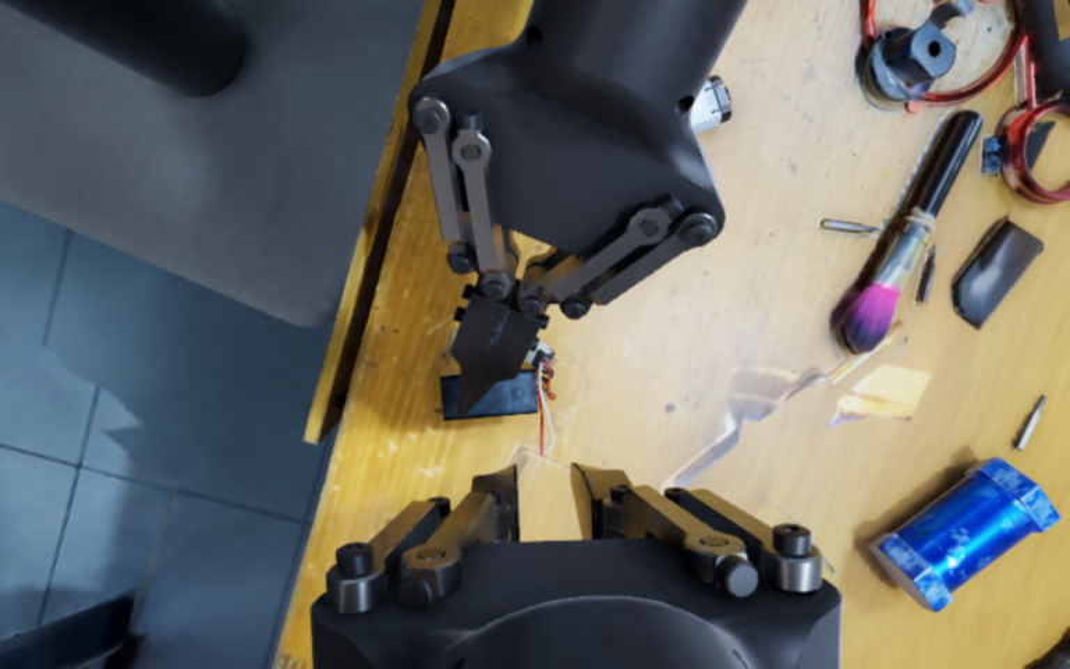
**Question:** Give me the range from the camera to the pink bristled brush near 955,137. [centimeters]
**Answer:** Somewhere near 27.9 centimeters.

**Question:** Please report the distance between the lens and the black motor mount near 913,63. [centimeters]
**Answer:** Maybe 26.2 centimeters.

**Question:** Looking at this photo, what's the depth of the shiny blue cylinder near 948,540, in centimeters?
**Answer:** 28.2 centimeters, roughly.

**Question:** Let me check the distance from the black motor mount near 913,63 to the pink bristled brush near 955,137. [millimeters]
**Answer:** Straight line: 41 millimeters.

